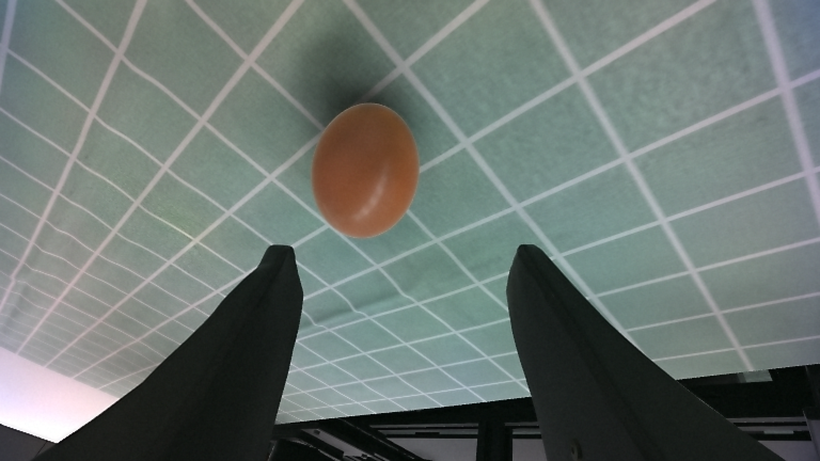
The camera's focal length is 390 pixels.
[INFO] fingertips to the brown egg at 364,163 along approach axis (meters): 0.04
[INFO] camera range to the spot at pixel 121,88 (meters): 0.18
[INFO] fingertips → the spot at pixel 190,117 (meters): 0.14
[INFO] the spot at pixel 679,313 sideways distance from gripper (meters): right by 0.15
